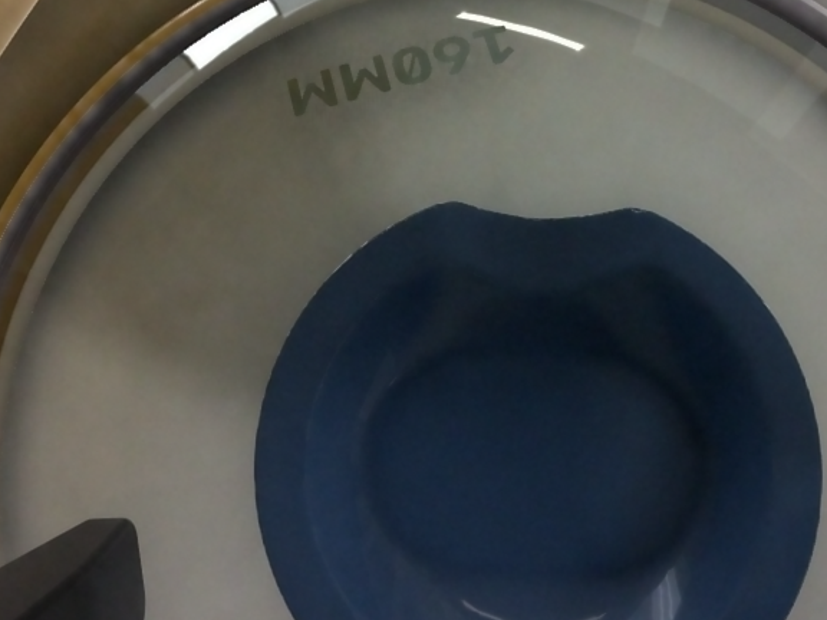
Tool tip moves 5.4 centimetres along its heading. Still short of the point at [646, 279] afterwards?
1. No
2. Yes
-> 1
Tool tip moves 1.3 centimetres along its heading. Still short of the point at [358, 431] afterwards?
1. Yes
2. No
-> 1
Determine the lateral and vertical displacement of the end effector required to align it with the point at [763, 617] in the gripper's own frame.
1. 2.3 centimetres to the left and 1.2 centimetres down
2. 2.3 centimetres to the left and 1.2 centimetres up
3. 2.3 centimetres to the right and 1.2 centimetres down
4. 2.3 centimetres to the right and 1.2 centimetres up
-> 3
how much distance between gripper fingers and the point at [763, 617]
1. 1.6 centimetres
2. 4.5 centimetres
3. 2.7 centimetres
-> 3
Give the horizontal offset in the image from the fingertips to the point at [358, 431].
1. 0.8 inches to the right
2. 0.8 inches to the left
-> 2
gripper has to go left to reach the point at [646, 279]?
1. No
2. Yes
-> 1
